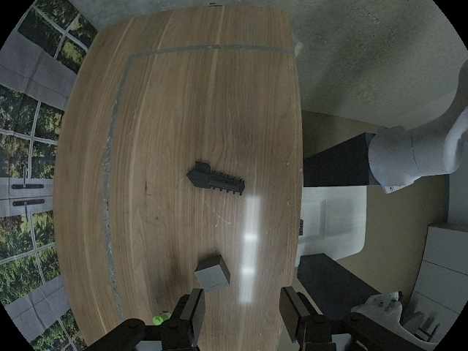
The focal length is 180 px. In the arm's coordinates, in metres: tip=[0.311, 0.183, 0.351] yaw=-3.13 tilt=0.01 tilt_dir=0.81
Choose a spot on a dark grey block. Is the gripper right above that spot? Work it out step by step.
Dark grey block: at (215, 273)
Where the gripper would land: (237, 224)
Gap right in the image ≈ -0.042 m
Gap up in the image ≈ -0.087 m
Image right, in the arm's axes = (cos(yaw), sin(yaw)) = (cos(-3.13), sin(-3.13)) = (-1.000, -0.012)
Image up, in the arm's axes = (-sin(yaw), cos(yaw)) = (0.012, -1.000)
Move = gap right × image right + gap up × image up = -0.042 × (-1.000, -0.012) + (-0.087) × (0.012, -1.000) = (0.041, 0.088) m
Target = tip + move = (0.311, 0.183) + (0.041, 0.088) = (0.352, 0.271) m
Length of the move = √(0.041² + 0.088²) = 0.097 m
Lined up (within 0.02 m)? 0.097 ≥ 0.02, so no
